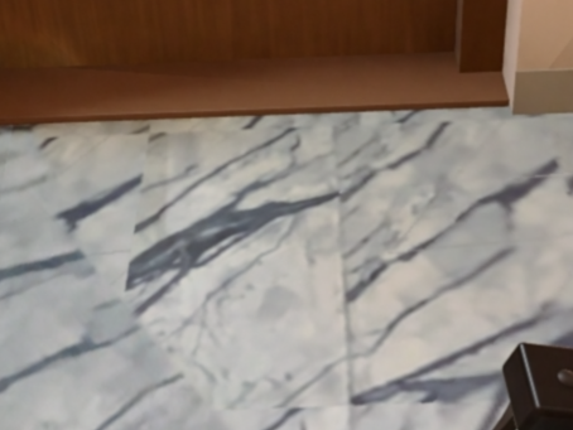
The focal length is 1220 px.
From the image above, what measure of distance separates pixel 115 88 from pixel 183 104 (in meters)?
0.12

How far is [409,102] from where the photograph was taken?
1.88 metres

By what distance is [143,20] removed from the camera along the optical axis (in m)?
1.98

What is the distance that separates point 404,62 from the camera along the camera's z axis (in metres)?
1.98

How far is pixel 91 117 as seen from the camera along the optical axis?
1.90 meters

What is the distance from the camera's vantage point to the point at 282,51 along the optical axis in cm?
200.7

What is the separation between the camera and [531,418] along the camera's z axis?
21.82 inches

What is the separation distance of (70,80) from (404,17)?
0.55 metres

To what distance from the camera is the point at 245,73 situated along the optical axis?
1.98 m

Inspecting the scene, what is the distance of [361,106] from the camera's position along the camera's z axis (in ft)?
6.18

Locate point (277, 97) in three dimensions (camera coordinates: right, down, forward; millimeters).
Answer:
(-15, -182, 1913)

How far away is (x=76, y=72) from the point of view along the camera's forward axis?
2008 millimetres

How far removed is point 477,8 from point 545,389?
1.39 meters

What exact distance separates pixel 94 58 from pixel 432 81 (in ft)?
1.81

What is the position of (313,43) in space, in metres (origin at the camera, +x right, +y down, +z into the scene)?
(0.044, -0.277, 1.998)

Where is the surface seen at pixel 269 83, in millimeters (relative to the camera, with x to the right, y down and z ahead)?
(-27, -207, 1949)

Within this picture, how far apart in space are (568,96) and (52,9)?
818 millimetres
